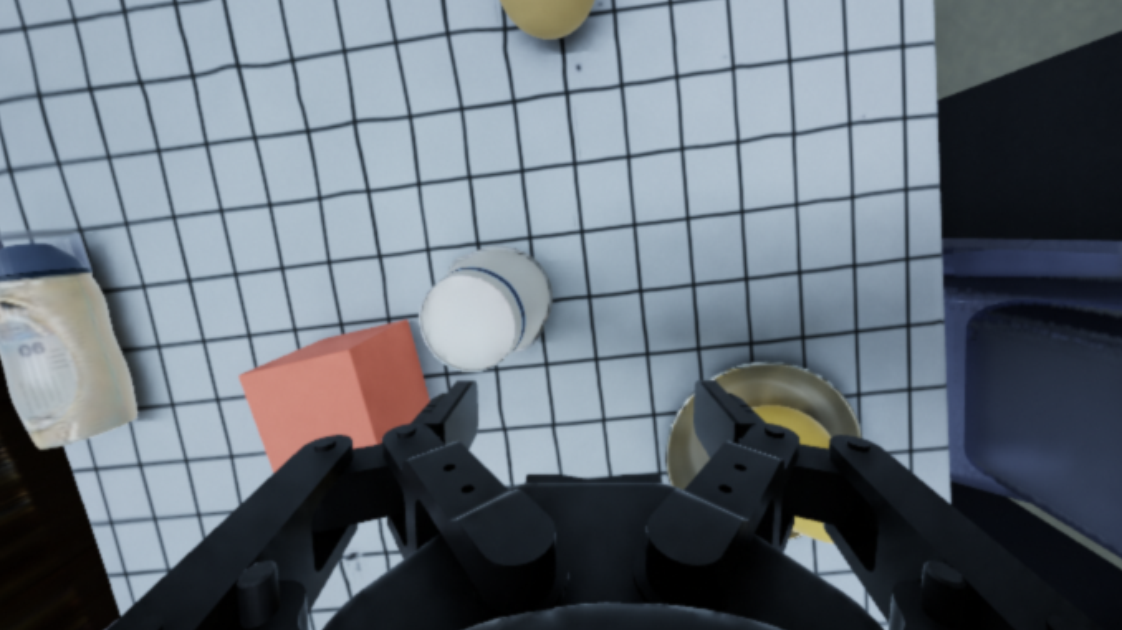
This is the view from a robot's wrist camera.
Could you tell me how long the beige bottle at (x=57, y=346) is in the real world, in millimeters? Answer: 114
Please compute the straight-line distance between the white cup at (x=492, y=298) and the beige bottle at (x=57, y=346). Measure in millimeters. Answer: 300
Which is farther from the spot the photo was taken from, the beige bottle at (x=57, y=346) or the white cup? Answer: beige bottle
